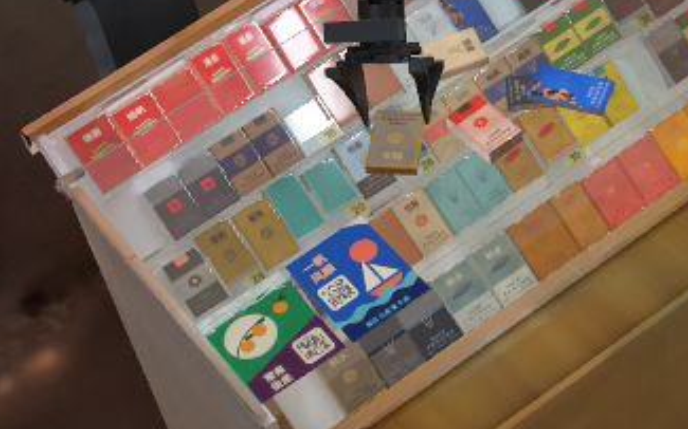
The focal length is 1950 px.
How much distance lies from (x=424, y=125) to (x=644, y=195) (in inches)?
17.85

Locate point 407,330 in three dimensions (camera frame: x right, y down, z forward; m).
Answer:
(0.087, 0.160, 2.674)

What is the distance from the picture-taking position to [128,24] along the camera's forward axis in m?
2.742

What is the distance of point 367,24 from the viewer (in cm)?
225.6

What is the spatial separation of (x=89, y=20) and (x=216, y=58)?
0.226 m

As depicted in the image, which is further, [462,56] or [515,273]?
[515,273]

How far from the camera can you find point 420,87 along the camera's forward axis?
2342 mm

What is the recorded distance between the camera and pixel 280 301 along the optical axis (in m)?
2.343

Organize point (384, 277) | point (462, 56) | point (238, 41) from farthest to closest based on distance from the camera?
point (238, 41)
point (462, 56)
point (384, 277)

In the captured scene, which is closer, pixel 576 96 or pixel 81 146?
pixel 576 96

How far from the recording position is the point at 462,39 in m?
2.537

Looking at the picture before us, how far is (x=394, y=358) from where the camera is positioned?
2664 mm

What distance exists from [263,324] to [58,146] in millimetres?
470

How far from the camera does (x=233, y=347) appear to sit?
2.312 meters

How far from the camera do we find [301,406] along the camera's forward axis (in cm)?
264.5

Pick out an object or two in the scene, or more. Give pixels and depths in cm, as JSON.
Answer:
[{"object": "gold edged cigarette pack", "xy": [401, 148], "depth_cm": 244.1}, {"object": "blue qr code sign", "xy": [341, 284], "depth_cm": 234.5}, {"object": "green qr code sign", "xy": [267, 362], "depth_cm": 229.2}, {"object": "blue patterned cigarette pack", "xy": [562, 85], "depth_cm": 245.2}]

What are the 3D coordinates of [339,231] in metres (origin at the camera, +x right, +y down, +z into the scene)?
(-0.005, 0.021, 2.393)

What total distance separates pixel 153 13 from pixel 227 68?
15.9cm
